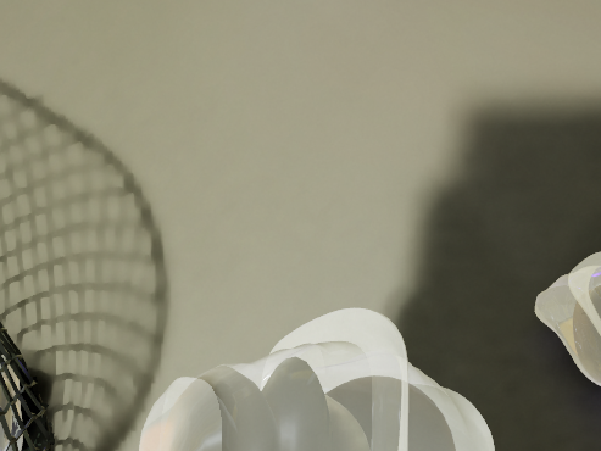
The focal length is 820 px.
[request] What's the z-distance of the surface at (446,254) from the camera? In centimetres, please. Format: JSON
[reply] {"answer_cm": 24.9}
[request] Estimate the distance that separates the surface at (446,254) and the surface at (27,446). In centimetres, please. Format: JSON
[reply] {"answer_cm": 14.0}
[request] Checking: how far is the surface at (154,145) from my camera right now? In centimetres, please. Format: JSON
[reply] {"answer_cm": 28.4}
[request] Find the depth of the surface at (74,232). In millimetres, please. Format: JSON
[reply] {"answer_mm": 277}
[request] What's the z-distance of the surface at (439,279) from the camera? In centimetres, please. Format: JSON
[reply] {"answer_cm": 24.6}
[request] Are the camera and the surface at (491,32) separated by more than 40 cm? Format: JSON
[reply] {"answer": false}
